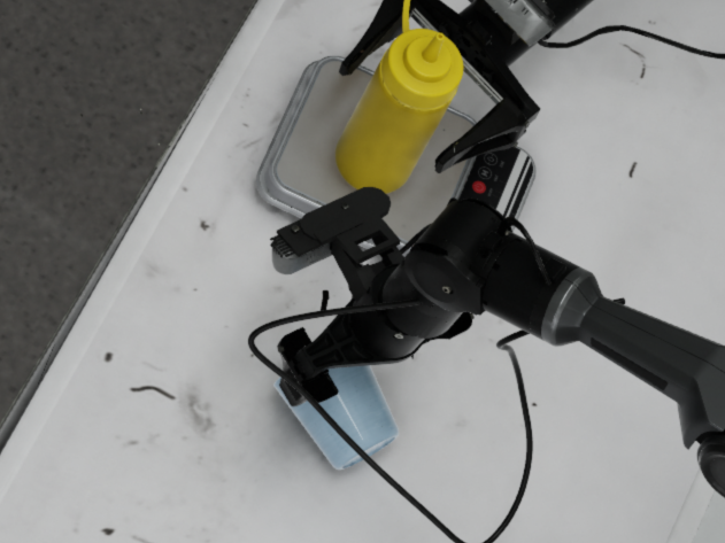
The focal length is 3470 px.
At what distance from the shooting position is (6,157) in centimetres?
262.2

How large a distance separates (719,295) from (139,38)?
526mm

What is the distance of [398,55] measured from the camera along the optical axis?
8.595ft

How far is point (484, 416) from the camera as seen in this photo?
8.980 feet

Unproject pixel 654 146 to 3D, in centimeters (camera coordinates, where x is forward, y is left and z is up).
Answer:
(288.7, -24.2, 10.4)

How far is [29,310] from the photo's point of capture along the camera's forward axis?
257.1 cm

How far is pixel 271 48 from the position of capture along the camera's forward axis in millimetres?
2836

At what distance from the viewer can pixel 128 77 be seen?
8.790 feet

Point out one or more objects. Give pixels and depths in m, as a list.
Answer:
- yellow squeeze bottle cap (424, 71): 2.610 m

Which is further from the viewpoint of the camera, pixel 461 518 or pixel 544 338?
pixel 461 518

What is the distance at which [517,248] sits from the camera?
239.0 centimetres

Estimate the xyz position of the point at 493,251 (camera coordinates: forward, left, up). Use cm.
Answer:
(239.0, -9.0, 1.3)

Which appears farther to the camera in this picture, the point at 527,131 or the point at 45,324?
the point at 527,131

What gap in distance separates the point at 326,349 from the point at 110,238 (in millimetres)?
205

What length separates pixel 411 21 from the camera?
2881mm

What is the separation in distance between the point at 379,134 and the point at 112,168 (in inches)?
8.20

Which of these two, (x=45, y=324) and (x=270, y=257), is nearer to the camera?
(x=45, y=324)

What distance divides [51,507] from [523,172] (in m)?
0.49
